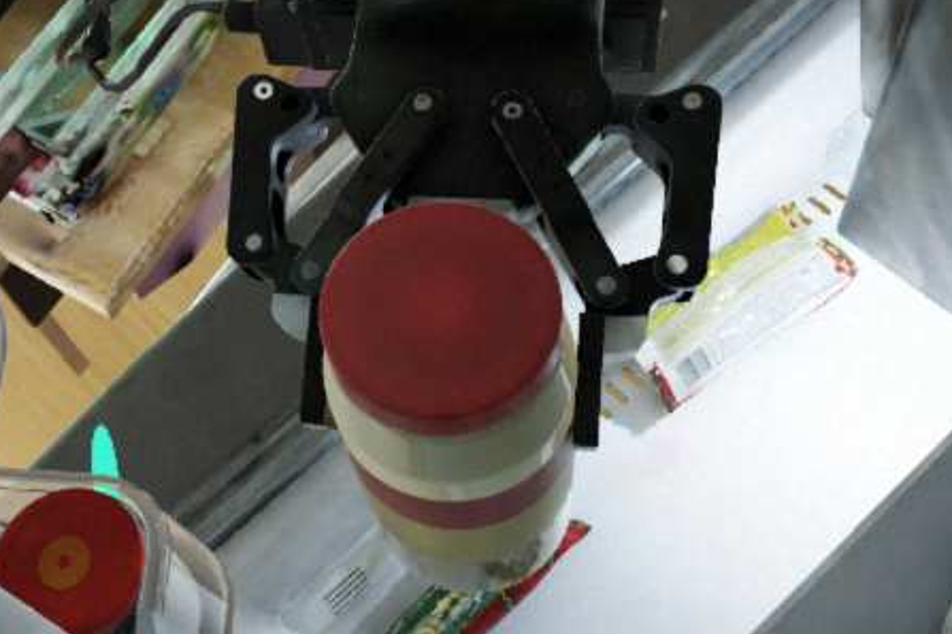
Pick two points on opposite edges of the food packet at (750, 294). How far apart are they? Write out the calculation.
True span ≈ 15.7 cm
Opposite edges: (645, 372), (826, 238)
Apparent span = √((826 - 645)² + (372 - 238)²) = 225 px
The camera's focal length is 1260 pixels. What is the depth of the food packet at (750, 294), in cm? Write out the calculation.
Depth = focal length × true span / apparent span = 1260 × 15.7 / 225 = 87.9 cm
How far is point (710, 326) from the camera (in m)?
0.823
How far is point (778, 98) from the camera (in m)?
0.800
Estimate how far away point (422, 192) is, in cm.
36.7
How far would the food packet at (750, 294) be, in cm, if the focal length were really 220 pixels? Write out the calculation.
Depth = focal length × true span / apparent span = 220 × 15.7 / 225 = 15.4 cm
